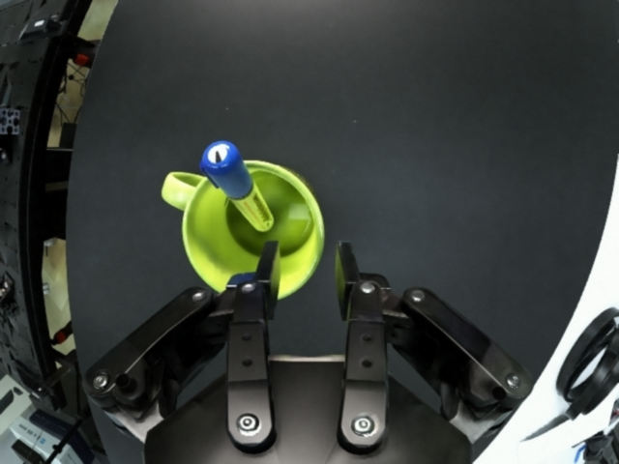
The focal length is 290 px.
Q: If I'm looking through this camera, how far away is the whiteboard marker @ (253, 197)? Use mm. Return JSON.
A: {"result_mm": 165}
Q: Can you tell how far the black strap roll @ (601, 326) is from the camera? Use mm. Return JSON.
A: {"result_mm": 291}
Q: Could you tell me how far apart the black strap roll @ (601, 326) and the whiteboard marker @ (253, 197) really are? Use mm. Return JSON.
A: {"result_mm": 575}
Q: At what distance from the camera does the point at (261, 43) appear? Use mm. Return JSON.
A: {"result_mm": 224}
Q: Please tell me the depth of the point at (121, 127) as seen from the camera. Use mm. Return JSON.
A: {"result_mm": 239}
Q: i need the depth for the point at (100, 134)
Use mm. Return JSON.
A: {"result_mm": 241}
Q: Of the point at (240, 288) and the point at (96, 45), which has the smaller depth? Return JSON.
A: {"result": "point at (240, 288)"}
